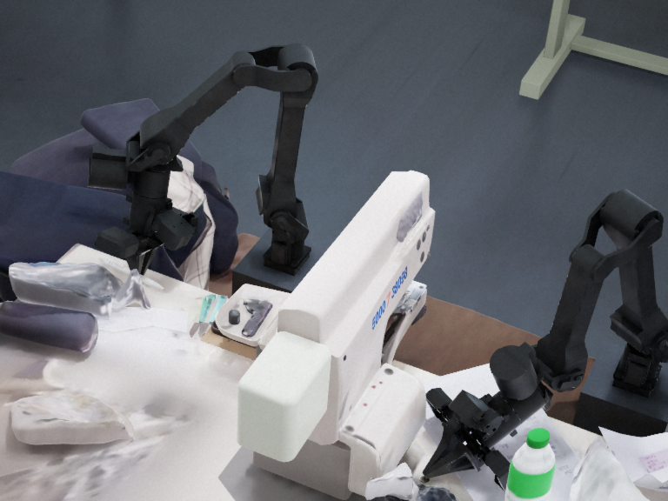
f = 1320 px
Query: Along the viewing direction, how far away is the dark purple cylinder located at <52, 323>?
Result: roughly 2.03 meters
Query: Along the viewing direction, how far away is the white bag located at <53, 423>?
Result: roughly 1.88 meters
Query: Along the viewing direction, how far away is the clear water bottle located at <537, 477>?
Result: roughly 1.70 meters
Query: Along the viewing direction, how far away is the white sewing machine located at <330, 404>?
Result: roughly 1.75 meters
